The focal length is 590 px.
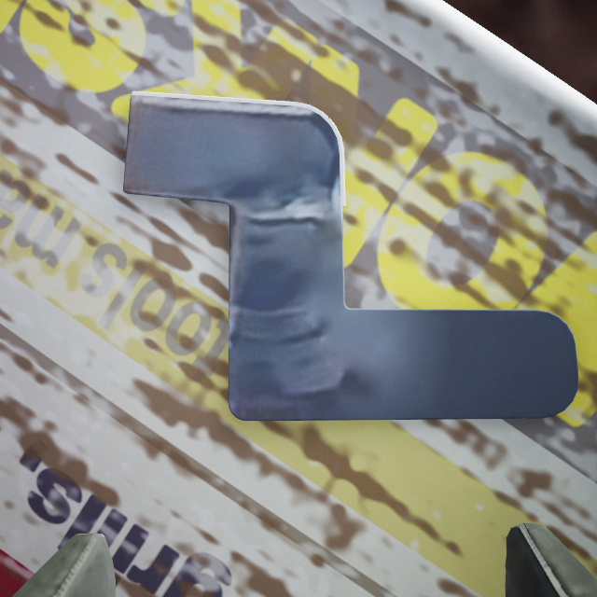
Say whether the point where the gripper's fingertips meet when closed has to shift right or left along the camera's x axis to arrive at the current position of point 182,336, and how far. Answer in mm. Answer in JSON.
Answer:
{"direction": "left", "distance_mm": 39}

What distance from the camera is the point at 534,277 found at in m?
0.191

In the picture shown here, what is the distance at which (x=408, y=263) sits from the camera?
192 mm

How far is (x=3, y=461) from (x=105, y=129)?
115 mm

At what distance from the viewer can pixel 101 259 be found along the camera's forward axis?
0.195m

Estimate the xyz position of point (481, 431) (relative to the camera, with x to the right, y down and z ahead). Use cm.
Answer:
(5.9, 4.3, 19.0)

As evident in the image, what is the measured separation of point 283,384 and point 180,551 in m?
0.064

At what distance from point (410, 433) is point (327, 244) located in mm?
66

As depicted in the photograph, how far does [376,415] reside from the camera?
188 millimetres

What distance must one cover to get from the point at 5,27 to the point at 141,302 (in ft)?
0.339

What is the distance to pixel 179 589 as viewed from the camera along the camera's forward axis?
192 millimetres

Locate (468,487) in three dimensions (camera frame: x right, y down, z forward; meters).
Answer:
(0.054, 0.060, 0.190)

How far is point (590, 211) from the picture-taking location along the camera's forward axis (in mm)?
191

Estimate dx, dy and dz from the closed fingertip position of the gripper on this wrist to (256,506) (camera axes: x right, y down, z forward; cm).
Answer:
(-1.5, 2.5, 9.3)

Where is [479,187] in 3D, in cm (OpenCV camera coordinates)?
(5.9, -3.6, 19.2)

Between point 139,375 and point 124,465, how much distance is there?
0.029 meters

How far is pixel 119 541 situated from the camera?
0.633 ft

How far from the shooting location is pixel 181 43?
0.196m

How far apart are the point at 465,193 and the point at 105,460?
5.73 inches

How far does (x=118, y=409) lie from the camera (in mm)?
194

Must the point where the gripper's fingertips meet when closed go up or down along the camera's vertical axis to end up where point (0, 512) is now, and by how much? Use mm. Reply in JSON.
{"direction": "down", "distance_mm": 28}

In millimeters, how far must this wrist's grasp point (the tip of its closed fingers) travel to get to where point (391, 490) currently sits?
98
